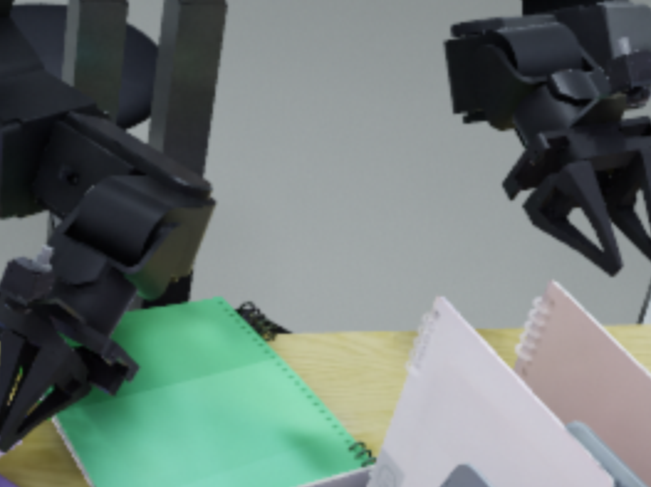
Need depth of the spot at pixel x=533, y=199 from the camera.
[A] 2.56 m
[B] 0.62 m
[C] 1.26 m
C
How far is the spot at pixel x=233, y=433 from the spot at pixel x=219, y=322?
[A] 0.24 m
[B] 0.14 m
B
Which has the lower depth value, the spot at pixel x=137, y=317 or the spot at pixel x=157, y=208?
[A] the spot at pixel x=157, y=208
[B] the spot at pixel x=137, y=317
A
